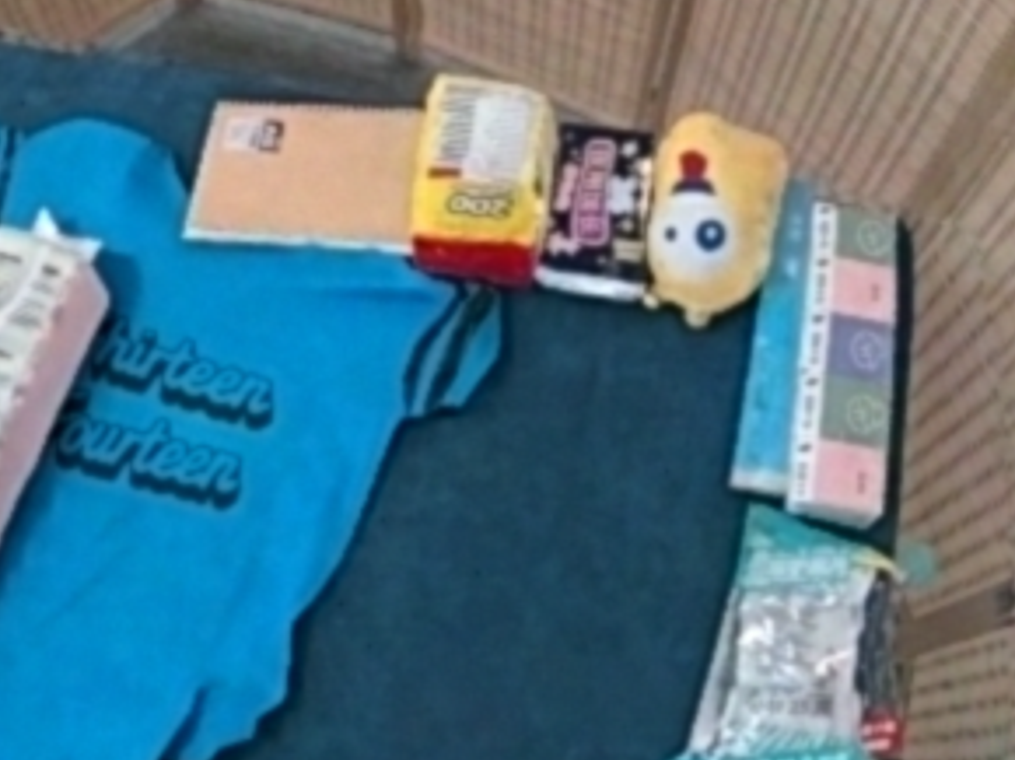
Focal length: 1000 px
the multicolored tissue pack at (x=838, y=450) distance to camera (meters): 0.739
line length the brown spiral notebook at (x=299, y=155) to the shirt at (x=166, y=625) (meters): 0.427
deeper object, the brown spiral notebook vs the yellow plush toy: brown spiral notebook
